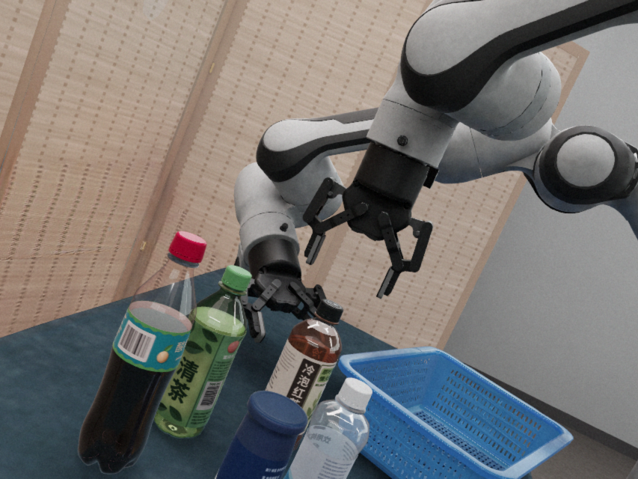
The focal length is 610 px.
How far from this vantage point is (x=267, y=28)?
65.93 inches

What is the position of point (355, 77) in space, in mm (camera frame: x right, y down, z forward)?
(101, -448, 1691)

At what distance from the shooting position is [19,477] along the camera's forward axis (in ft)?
1.736

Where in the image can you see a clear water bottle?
(330, 457)

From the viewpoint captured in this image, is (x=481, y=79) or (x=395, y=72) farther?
(x=395, y=72)

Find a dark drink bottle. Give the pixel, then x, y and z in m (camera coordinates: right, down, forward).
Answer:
(125,387), at (-0.177, 0.135, 0.554)

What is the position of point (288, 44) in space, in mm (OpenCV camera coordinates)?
(-85, -537, 1681)

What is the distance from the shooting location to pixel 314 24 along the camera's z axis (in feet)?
5.478

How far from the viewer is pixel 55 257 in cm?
153.4

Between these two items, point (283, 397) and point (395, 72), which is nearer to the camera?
point (283, 397)

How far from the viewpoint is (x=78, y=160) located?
146.4 cm

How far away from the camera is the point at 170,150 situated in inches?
67.35

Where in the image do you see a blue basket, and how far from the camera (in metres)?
(436,366), 1.080 metres

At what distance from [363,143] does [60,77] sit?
2.645ft

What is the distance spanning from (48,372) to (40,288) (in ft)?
3.027

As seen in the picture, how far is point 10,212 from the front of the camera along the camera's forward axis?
4.490 feet

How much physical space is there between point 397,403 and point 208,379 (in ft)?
0.819

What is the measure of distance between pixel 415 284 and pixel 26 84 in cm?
121.5

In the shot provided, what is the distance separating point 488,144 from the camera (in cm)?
86.2
